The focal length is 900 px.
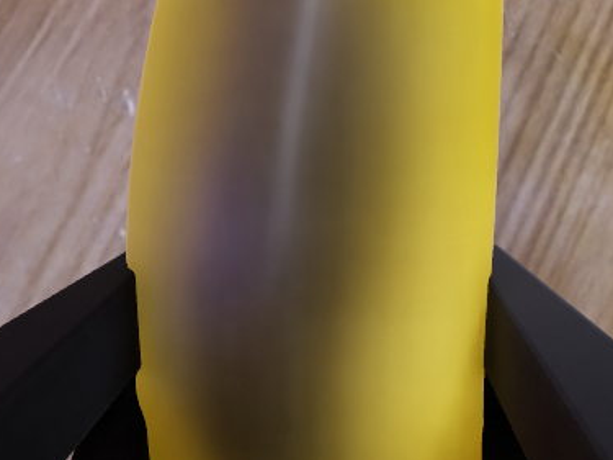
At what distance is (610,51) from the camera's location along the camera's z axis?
0.933 ft

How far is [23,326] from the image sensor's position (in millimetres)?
74

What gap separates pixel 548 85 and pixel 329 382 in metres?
0.226

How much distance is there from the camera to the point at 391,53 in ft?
0.239

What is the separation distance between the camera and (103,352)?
7.9cm

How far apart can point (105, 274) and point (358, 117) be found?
1.22 inches

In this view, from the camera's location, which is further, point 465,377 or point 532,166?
point 532,166

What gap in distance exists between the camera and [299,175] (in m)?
0.073

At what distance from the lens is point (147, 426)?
9.2 centimetres

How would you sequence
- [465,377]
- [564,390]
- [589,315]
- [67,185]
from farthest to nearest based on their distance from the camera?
[67,185] → [589,315] → [465,377] → [564,390]

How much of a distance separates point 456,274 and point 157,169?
28 mm

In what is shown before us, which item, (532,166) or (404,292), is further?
(532,166)

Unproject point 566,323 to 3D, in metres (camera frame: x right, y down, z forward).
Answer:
(0.021, 0.008, 0.071)

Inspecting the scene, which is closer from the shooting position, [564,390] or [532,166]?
[564,390]

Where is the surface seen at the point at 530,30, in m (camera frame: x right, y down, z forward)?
(0.072, -0.064, 0.288)

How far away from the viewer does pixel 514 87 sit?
0.284 m

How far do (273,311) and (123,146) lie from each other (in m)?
0.224

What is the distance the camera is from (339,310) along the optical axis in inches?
3.00

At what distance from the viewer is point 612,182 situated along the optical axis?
0.274 meters

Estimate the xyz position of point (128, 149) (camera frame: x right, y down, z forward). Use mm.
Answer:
(-56, -25, 290)

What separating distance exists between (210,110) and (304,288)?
1.7 cm

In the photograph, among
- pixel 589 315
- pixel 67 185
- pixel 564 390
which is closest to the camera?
pixel 564 390
